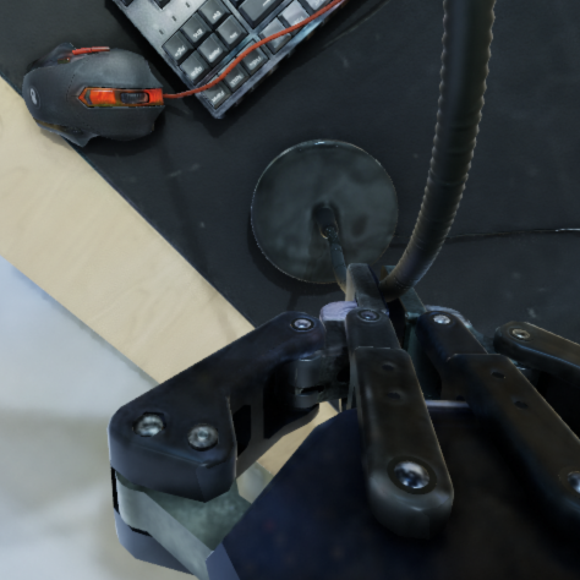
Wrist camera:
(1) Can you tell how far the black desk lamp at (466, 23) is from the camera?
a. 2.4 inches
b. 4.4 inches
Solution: a. 2.4 inches
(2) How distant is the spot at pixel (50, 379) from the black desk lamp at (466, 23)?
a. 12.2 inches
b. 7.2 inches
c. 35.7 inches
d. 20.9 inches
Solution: c. 35.7 inches
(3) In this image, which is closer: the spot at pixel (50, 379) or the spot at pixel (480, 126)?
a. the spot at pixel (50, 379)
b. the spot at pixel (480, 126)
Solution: b. the spot at pixel (480, 126)
